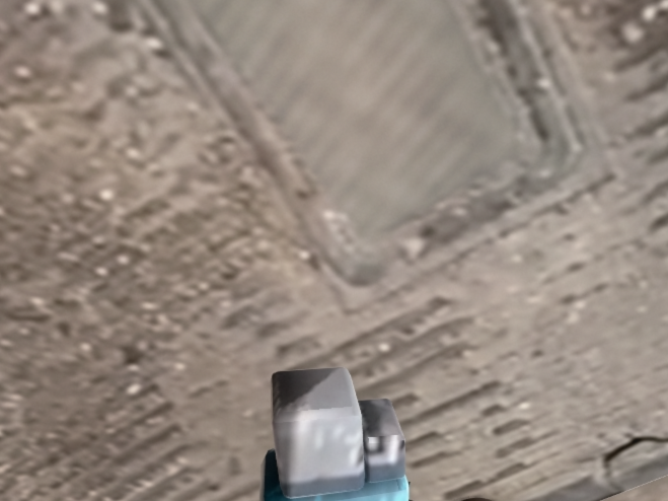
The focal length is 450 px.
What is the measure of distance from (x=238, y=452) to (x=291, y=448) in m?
0.08

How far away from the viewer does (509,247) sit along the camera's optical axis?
4.08 inches

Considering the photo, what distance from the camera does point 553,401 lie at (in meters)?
0.12

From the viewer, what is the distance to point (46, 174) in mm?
106

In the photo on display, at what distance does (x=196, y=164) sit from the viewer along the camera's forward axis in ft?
0.34

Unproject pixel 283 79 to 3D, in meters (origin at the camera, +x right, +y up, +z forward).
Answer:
(-0.010, 0.036, 0.094)

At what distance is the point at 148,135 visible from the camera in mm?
101

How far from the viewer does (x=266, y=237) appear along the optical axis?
10.8 centimetres

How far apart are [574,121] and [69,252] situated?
4.72 inches

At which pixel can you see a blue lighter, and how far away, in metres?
[357,482], 0.068 metres

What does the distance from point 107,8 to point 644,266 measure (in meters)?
0.13

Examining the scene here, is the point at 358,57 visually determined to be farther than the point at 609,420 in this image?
No

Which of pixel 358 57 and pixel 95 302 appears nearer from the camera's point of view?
pixel 358 57

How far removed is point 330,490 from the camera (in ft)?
0.22

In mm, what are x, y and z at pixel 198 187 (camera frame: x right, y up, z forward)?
(-31, 14, 105)

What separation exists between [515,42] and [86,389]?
13.7 cm

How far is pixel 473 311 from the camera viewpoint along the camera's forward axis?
11.0 centimetres

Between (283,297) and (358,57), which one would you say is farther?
(283,297)
